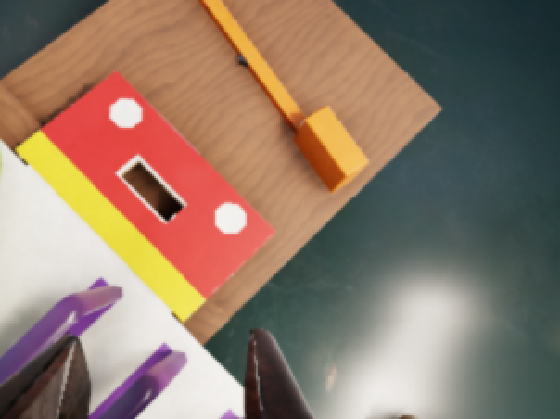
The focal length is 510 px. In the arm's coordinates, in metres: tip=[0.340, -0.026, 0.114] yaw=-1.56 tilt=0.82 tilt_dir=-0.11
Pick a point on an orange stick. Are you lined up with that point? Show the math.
Orange stick: at (332, 141)
Spot straight below the gripper: (167, 363)
Offset right in the image ≈ 0.061 m
Offset up in the image ≈ 0.083 m
Image right, in the arm's axes = (cos(yaw), sin(yaw)) = (cos(-1.56), sin(-1.56)) = (0.011, -1.000)
Image up, in the arm's axes = (-sin(yaw), cos(yaw)) = (1.000, 0.011)
Move = offset right × image right + offset up × image up = 0.061 × (0.011, -1.000) + 0.083 × (1.000, 0.011) = (0.084, -0.060) m
New position = tip + move = (0.340, -0.026) + (0.084, -0.060) = (0.424, -0.086) m
Distance to move = √(0.084² + (-0.060)²) = 0.103 m
Lined up (within 0.02 m)? 0.103 ≥ 0.02, so no
